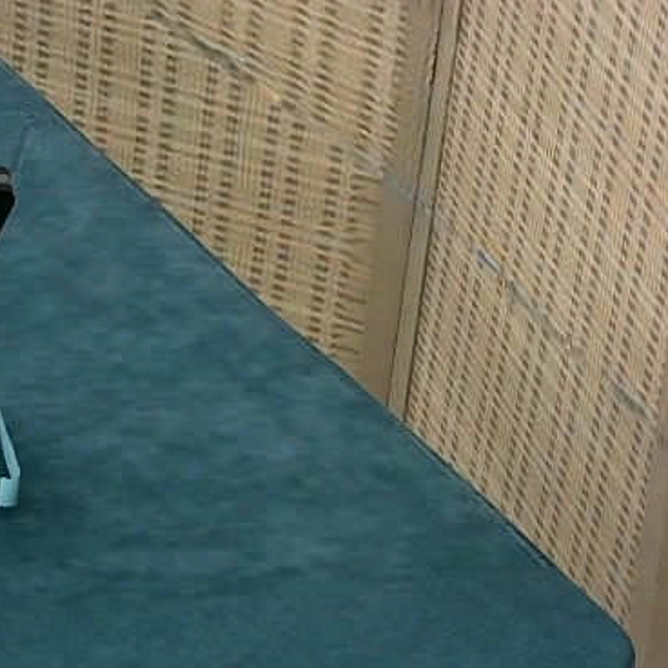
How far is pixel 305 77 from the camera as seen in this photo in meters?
2.841

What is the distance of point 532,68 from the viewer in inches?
101.76

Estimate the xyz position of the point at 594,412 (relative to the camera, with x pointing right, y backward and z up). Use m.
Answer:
(0.210, -2.543, -0.064)

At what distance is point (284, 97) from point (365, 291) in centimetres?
20.5

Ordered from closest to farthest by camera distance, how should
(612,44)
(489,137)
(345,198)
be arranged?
(612,44) < (489,137) < (345,198)

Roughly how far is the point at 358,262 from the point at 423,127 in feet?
0.547

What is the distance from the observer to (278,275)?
2.963 m

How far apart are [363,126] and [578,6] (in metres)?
0.404

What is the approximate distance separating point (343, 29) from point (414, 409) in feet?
1.215

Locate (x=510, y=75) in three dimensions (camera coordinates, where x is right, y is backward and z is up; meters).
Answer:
(0.148, -2.631, 0.216)

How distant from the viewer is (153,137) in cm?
293.4

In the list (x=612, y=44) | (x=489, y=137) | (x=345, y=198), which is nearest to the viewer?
(x=612, y=44)

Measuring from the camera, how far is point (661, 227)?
238.1 centimetres

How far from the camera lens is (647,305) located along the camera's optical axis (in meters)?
2.422

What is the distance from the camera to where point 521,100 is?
2.614 m

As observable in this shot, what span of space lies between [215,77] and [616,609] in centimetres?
65.5

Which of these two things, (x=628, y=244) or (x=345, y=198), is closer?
(x=628, y=244)

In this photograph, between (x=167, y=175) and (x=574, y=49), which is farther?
(x=167, y=175)

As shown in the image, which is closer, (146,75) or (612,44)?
(612,44)

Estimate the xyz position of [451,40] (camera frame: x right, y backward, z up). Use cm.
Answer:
(10.2, -274.0, 25.5)

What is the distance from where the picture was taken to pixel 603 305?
2501 mm

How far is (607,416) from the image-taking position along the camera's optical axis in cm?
252.0

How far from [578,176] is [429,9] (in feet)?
1.001
